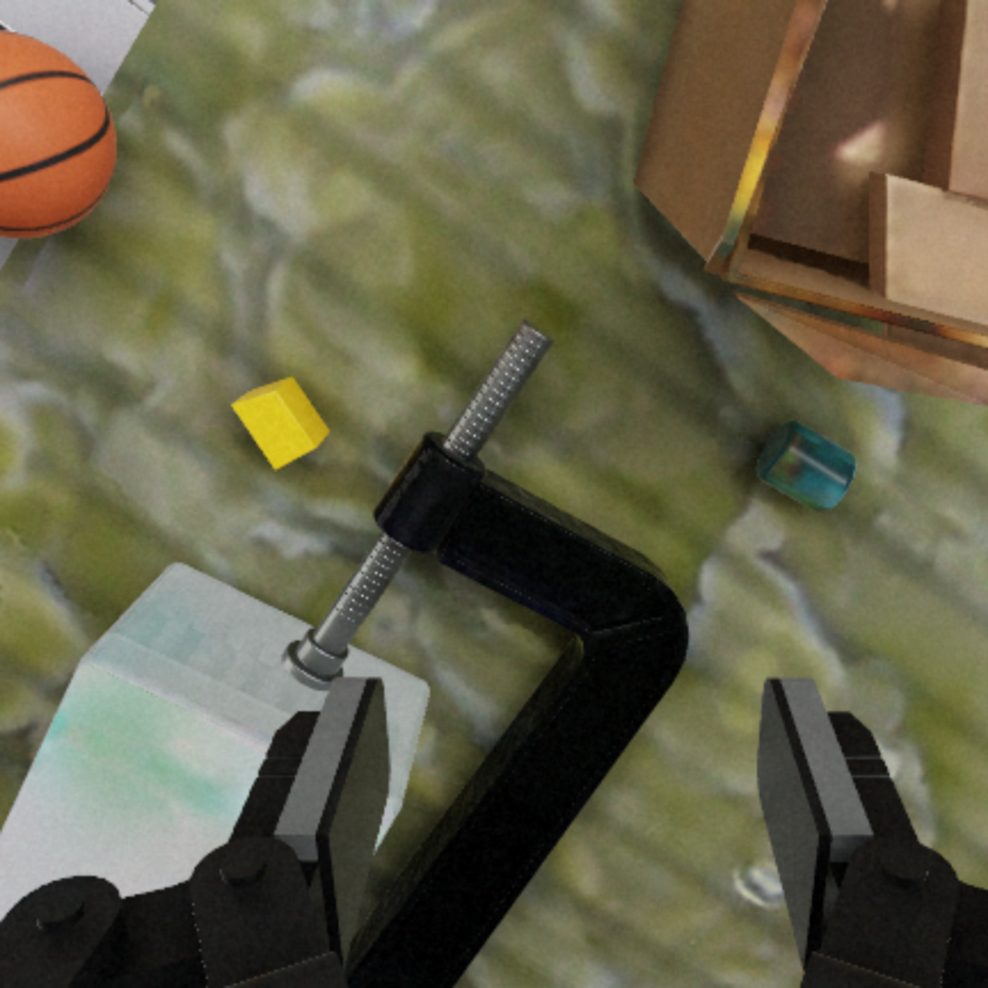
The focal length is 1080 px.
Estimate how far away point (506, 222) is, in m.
0.38
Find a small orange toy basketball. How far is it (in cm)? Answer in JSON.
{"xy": [21, 120], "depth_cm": 31.3}
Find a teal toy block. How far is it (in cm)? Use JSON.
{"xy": [817, 483], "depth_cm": 38.1}
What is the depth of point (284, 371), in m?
0.39
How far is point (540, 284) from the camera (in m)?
0.38
